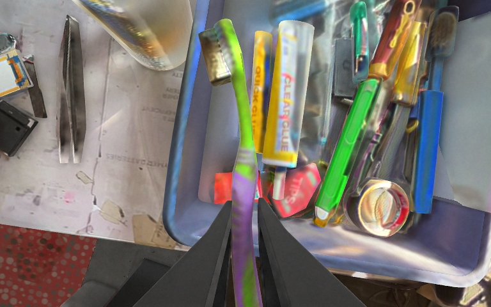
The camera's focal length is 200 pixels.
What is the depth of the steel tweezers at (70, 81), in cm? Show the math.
Real size ≈ 12.3 cm
Edges: (70, 16), (70, 142)
Size in the image = 142 - 16 = 126 px
Distance = focal length · real size / size in the image = 200 · 12.3 / 126 = 19.5 cm
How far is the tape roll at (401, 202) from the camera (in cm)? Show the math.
Real size ≈ 5.5 cm
Edges: (367, 234), (383, 179)
Size in the image = √((383 - 367)² + (234 - 179)²) = 57 px
Distance = focal length · real size / size in the image = 200 · 5.5 / 57 = 19.3 cm
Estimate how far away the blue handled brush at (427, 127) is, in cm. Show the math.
Real size ≈ 19.0 cm
Edges: (416, 212), (445, 6)
Size in the image = √((445 - 416)² + (212 - 6)²) = 208 px
Distance = focal length · real size / size in the image = 200 · 19.0 / 208 = 18.3 cm
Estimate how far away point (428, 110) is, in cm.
18.4
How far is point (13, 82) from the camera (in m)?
0.198
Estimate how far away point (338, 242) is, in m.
0.175
